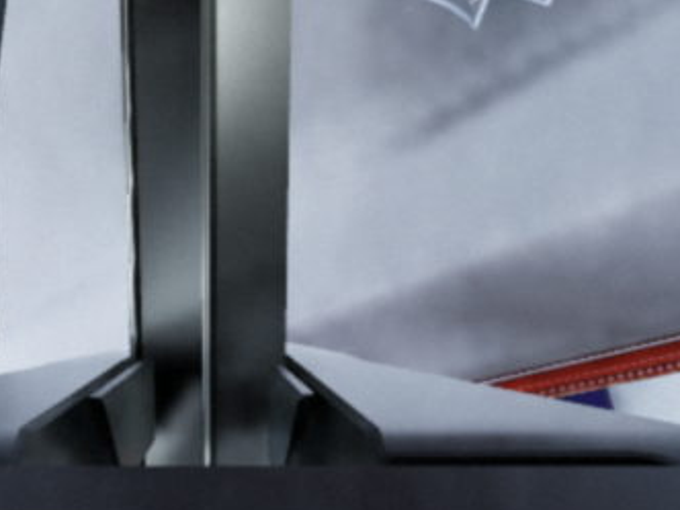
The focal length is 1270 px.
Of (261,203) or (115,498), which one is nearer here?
(115,498)

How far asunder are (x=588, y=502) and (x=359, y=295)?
0.642 feet

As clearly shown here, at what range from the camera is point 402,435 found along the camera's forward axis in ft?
0.254

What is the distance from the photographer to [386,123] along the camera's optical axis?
0.253 meters

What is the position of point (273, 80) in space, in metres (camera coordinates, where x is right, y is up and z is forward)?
(-0.006, 0.015, 0.106)

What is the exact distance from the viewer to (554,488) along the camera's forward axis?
0.234ft

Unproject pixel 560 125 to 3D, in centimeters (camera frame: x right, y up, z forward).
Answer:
(3.6, 2.1, 21.5)

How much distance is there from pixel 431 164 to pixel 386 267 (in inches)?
1.00

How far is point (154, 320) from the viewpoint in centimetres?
12.5

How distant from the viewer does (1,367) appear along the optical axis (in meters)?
0.445

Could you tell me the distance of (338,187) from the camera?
0.268 meters

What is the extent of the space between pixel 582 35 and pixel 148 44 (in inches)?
4.40

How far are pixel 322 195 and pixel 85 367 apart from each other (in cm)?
15.8

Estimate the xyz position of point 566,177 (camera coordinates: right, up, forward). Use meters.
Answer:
(0.037, 0.013, 0.215)

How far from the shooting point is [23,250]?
418 millimetres

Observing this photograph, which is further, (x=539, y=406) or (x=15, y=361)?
(x=15, y=361)

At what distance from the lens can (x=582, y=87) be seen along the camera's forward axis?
210 mm

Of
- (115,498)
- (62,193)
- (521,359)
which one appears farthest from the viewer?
(62,193)

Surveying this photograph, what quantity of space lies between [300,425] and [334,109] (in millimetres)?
175

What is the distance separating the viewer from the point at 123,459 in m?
0.104

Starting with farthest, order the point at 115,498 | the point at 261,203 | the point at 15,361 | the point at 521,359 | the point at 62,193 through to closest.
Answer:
1. the point at 15,361
2. the point at 62,193
3. the point at 521,359
4. the point at 261,203
5. the point at 115,498

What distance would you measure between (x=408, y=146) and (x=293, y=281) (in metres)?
0.052
